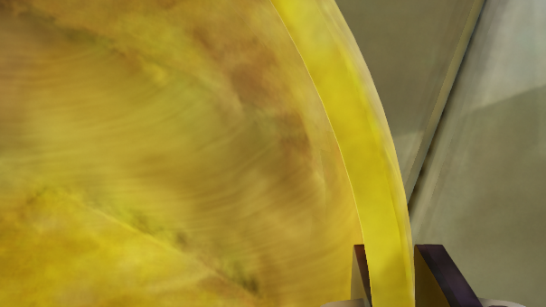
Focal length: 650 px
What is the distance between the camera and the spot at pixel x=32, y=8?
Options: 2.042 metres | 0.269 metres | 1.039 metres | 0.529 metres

0.269 metres

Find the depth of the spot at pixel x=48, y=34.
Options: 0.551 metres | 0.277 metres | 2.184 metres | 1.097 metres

0.277 metres

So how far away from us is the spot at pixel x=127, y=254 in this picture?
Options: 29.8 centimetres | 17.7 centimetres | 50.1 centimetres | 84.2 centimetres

29.8 centimetres

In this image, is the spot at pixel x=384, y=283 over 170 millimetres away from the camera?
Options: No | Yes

No

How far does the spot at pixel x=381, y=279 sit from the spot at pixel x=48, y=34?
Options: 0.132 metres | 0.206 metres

0.206 metres

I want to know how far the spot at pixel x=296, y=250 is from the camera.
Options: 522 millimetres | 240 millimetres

240 millimetres

